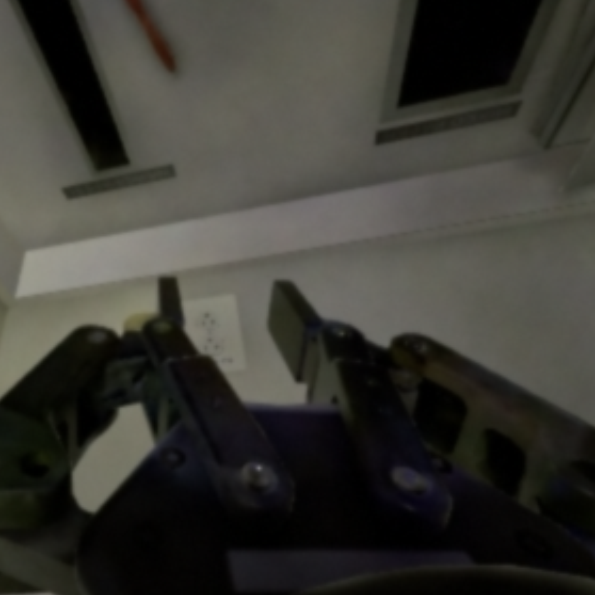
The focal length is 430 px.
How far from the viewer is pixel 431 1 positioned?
867 millimetres

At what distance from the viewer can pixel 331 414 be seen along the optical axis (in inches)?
4.19

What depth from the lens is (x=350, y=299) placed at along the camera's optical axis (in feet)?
2.067

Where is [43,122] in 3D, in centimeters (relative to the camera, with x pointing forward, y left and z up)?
(45.6, 32.8, 22.7)

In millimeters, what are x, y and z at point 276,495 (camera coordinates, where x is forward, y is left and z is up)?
(74, 6, -30)

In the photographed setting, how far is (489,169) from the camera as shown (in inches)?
28.86

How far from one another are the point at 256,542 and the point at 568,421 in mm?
77

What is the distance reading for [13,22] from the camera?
1.170 feet

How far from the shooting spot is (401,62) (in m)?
0.553

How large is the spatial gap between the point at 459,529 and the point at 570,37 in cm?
66.2

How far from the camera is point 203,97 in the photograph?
0.504 m

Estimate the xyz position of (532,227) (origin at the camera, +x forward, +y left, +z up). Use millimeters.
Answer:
(703, -270, 103)

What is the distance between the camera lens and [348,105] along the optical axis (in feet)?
1.906

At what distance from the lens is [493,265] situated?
2.188ft
